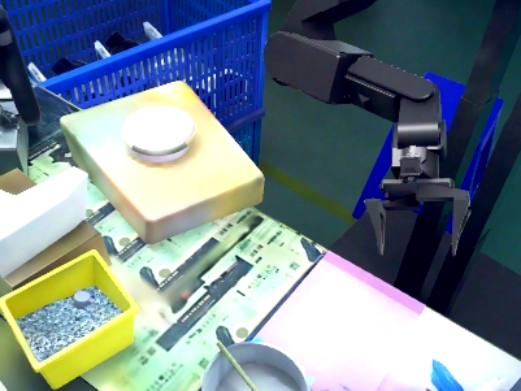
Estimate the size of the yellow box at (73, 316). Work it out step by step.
Actual span ≈ 14.0 cm
Edges: (48, 272), (99, 363)
Span in the image = sqrt((99 - 48)^2 + (363 - 272)^2) = 104 px
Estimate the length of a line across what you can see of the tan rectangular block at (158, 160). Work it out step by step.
Actual span ≈ 24.3 cm
Edges: (94, 185), (229, 133)
Span in the image = sqrt((229 - 94)^2 + (185 - 133)^2) = 145 px
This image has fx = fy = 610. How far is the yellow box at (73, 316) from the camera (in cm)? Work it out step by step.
Distance = focal length * actual span / span in the image = 610 * 14.0 / 104 = 82.1 cm
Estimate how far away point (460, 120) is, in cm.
115.4
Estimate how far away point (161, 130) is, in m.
0.99
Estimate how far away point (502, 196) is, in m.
1.24
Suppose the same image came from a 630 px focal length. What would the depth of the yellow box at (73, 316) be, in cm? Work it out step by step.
Distance = focal length * actual span / span in the image = 630 * 14.0 / 104 = 84.8 cm
